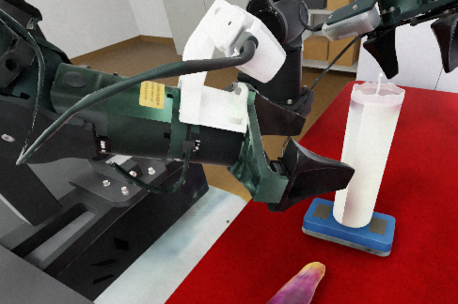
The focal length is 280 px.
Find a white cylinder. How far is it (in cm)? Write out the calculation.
Position in the image: (371, 139)
Endpoints: (343, 144), (387, 156)
Apparent size = √((387 - 343)² + (156 - 144)²) = 46 px
True size ≈ 4.7 cm
Depth = focal length × true size / apparent size = 280 × 4.7 / 46 = 28.6 cm
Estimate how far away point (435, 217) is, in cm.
38.4
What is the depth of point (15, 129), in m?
0.16
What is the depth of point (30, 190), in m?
0.34
